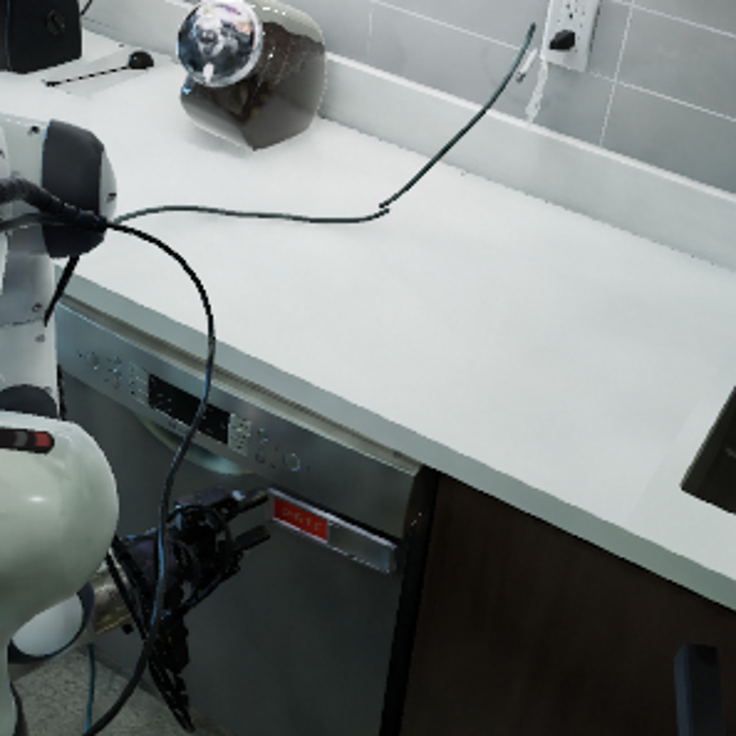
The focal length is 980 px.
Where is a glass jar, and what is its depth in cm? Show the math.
Location: (276, 112)
Endpoints: (228, 140), (294, 7)
Size in the image = √((294 − 228)² + (140 − 7)²) = 148 px
True size ≈ 21.6 cm
Distance from the camera = focal length × true size / size in the image = 980 × 21.6 / 148 = 143.0 cm
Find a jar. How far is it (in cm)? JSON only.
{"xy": [236, 40], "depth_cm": 137.3}
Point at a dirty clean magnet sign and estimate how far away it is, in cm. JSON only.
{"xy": [278, 506], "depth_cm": 116.5}
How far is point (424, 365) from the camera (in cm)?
111.6
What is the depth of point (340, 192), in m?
1.42
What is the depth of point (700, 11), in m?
1.27
